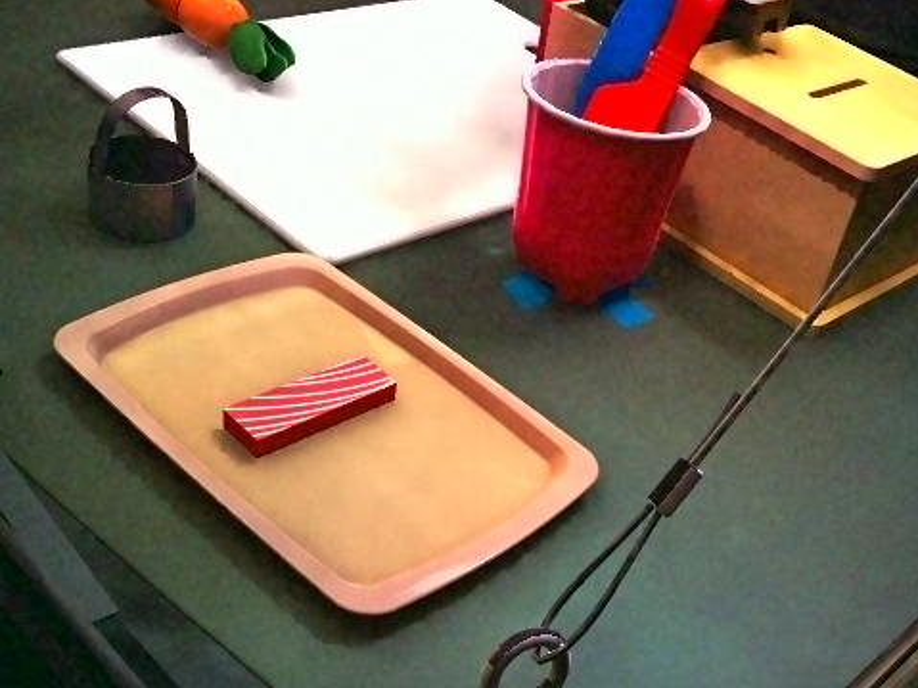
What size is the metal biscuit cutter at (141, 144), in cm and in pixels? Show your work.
True size ≈ 7.8 cm
Edges: (141, 88), (141, 242)
Size in pixels = 242 - 88 = 154 px
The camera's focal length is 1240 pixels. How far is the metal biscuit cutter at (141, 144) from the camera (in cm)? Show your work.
Distance = focal length * true size / size in pixels = 1240 * 7.8 / 154 = 62.8 cm
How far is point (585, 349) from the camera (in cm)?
64.8
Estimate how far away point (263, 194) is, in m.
0.692
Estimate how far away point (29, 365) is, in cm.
54.4
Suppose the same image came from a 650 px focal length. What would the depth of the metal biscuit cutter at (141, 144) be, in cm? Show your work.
Distance = focal length * true size / size in pixels = 650 * 7.8 / 154 = 32.9 cm
